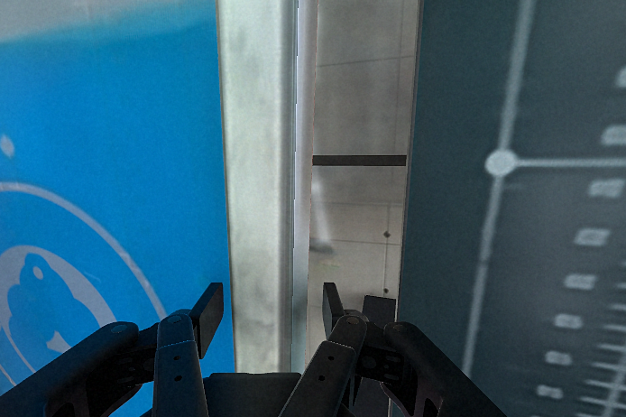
How much do I need to move up or down, in my own frame, to center the gripper on pixel <13, 211>? Answer in a sentence.
=> I'd say 4.0 centimetres up.
Checking: how far is pixel <59, 2> from my camera right now? Tell me briefly.
=> 15.3 centimetres from the camera.
Robot, how far are your fingertips from pixel <98, 20>? Tell me briefly.
=> Around 18.2 centimetres to pixel <98, 20>.
Tell me the sideways distance I'd have to cover to line up with pixel <59, 2>. Tell me briefly.
=> Close to 11.9 centimetres to the left.
How far in front of the tool tip does pixel <13, 211> sit along the approach axis, ignoring sideways offset? Answer in a sentence.
=> It's 6.9 centimetres.
Tell me whether pixel <13, 211> sits left of the fingers.
=> Yes
wrist camera: gripper needs up or down to point at pixel <59, 2>? Answer in a sentence.
=> Head up to aim at pixel <59, 2>.
